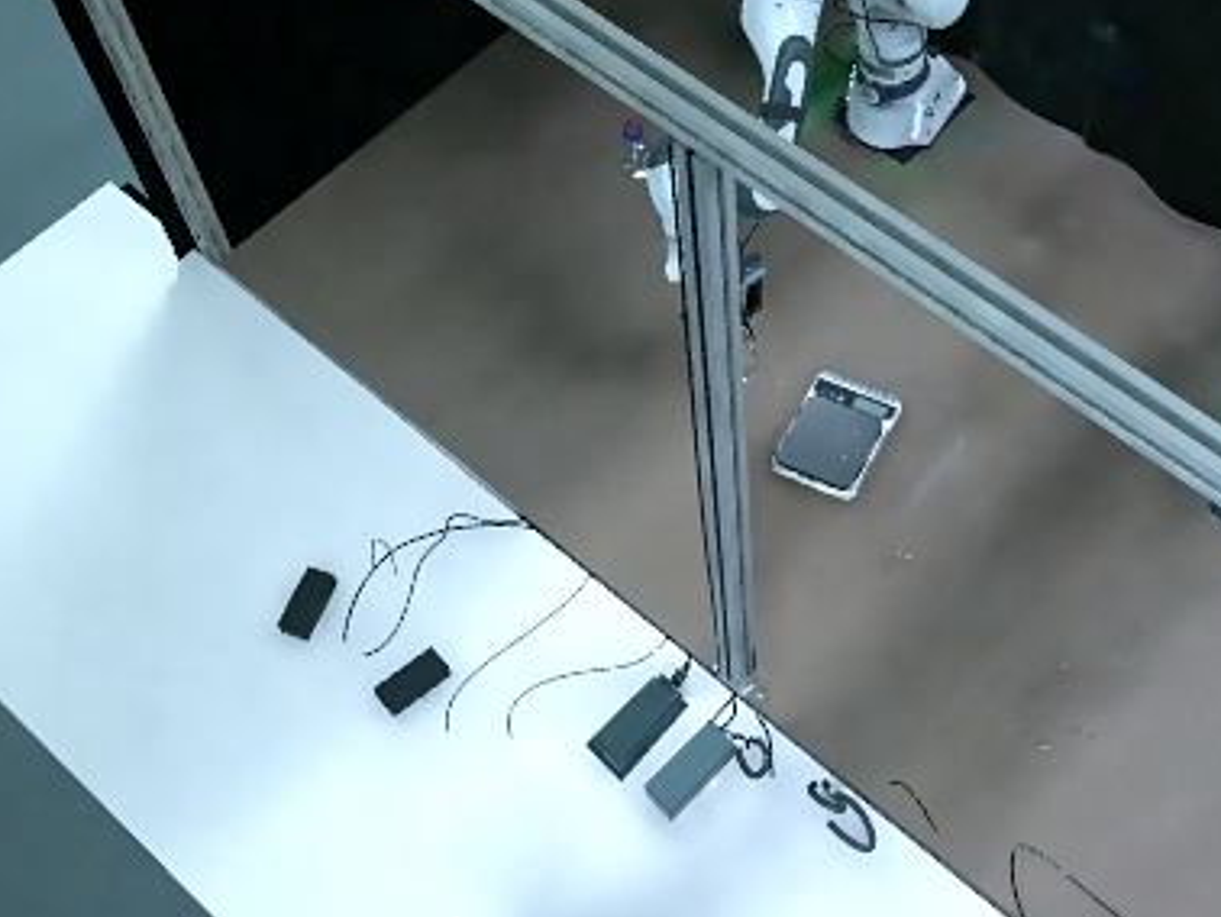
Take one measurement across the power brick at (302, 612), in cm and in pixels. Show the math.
Real span ~ 11.2 cm
Edges: (291, 635), (323, 572)
Apparent span = sqrt((323 - 291)**2 + (635 - 572)**2) = 71 px
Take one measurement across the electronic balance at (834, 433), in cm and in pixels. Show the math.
Real span ~ 14.6 cm
Edges: (795, 413), (874, 455)
Apparent span = sqrt((874 - 795)**2 + (455 - 413)**2) = 89 px
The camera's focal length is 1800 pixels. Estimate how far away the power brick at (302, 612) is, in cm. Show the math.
Distance from the camera = focal length * real span / apparent span = 1800 * 11.2 / 71 = 283.9 cm
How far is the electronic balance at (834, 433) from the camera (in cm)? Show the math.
Distance from the camera = focal length * real span / apparent span = 1800 * 14.6 / 89 = 295.3 cm
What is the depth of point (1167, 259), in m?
3.024
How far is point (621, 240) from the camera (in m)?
3.099
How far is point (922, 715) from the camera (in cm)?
266.9
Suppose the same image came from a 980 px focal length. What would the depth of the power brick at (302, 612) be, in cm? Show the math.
Distance from the camera = focal length * real span / apparent span = 980 * 11.2 / 71 = 154.6 cm
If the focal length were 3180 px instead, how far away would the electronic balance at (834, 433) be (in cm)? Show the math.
Distance from the camera = focal length * real span / apparent span = 3180 * 14.6 / 89 = 521.7 cm
